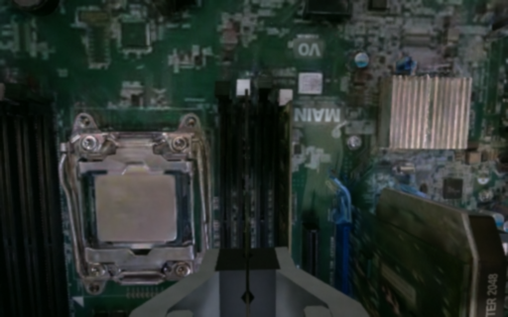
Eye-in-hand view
> Relative to the gripper, is the green ram module seen at (286, 232) on the left? Write 1 for yes and 0 for no.
0
> I need the offset from my fingertips to the silver processor seen at (141, 202) along my own left/right, up/down and forward/back axes. Measure in centimetres.
left by 5.6, then up by 1.5, then forward by 3.6
> Please estimate how far the green ram module seen at (286, 232) lies ahead of the gripper tips along its pointing axis. Measure in centimetres. Digits only.
1.6
